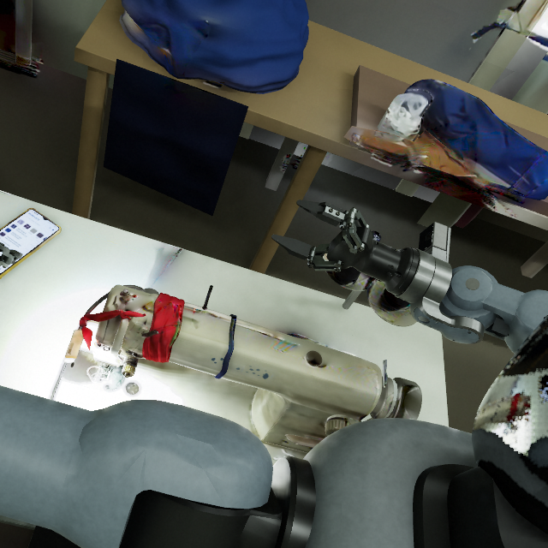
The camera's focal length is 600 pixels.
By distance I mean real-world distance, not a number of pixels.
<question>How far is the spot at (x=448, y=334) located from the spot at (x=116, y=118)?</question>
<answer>119.8 cm</answer>
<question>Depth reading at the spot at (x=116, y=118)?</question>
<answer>168.4 cm</answer>
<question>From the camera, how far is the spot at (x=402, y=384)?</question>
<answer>95.6 cm</answer>
